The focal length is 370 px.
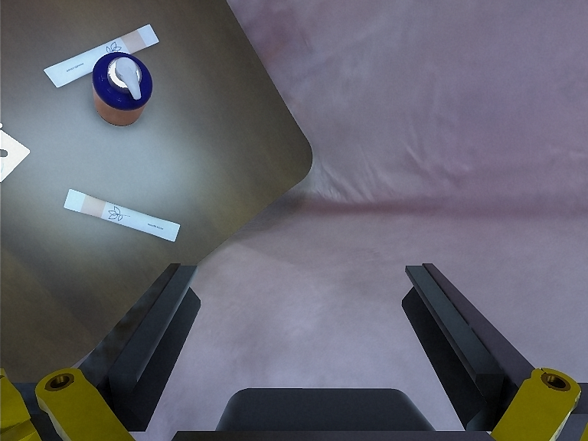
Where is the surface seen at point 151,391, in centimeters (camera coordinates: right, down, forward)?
(-4.3, 5.2, 11.4)

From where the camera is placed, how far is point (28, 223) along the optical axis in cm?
45.8

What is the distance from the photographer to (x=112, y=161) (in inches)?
19.46

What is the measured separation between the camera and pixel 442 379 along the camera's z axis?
0.123 m

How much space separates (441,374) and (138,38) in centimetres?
53.1

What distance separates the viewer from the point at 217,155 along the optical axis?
0.559m

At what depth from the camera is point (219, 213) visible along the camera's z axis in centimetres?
56.9

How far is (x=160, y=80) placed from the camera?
512mm

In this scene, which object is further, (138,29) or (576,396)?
(138,29)

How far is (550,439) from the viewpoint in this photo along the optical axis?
0.075 metres

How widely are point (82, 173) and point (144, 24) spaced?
0.701 feet

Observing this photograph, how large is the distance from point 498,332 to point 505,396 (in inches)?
0.84

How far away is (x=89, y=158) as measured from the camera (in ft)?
1.579

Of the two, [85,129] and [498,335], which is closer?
[498,335]

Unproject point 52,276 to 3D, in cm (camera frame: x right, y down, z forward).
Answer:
(-30.7, 7.1, 47.5)

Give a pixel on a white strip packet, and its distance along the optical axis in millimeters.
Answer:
(65, 68), 456 millimeters

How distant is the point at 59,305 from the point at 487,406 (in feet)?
1.714

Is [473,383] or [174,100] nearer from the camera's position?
[473,383]
